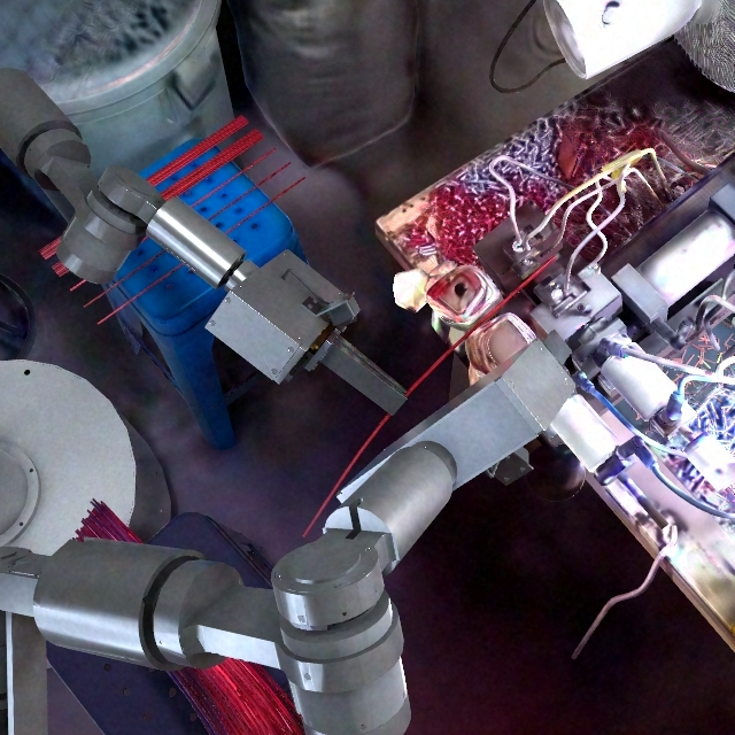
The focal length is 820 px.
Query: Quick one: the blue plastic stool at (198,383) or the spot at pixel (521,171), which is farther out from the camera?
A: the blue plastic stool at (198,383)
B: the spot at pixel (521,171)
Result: A
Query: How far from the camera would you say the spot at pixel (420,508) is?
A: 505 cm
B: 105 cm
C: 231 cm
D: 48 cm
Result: D
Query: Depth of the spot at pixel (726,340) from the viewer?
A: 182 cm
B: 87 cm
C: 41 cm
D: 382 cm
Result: B
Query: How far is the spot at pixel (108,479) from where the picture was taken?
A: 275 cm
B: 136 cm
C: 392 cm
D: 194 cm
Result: B
